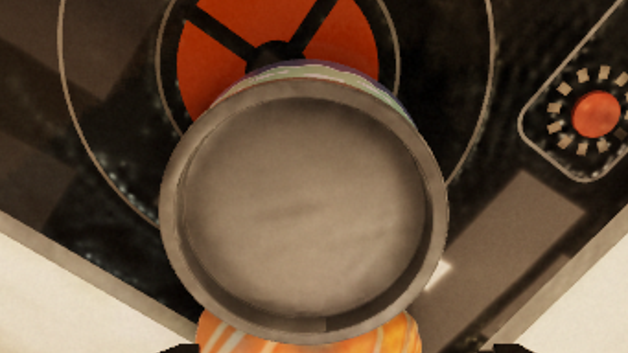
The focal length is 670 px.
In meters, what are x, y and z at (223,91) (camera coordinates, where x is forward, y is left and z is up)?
(0.173, 0.023, 0.021)

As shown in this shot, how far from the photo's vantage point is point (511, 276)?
0.189m

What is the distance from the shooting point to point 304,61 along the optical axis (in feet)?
0.545

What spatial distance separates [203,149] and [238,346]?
0.054 meters

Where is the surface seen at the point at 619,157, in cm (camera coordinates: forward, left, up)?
(17.6, -8.0, 0.5)

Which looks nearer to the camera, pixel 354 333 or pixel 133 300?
pixel 354 333

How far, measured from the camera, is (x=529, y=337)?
201 millimetres

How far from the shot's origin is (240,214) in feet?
0.520

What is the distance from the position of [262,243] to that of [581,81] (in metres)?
0.088

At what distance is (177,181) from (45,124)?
2.01 inches

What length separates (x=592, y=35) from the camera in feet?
0.543

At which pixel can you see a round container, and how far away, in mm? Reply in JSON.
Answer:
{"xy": [328, 197], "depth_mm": 156}

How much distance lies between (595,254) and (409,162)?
7.0cm

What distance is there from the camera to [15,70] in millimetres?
173

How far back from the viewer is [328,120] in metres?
0.150

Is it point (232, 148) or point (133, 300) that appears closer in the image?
point (232, 148)

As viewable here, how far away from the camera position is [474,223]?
7.22 inches
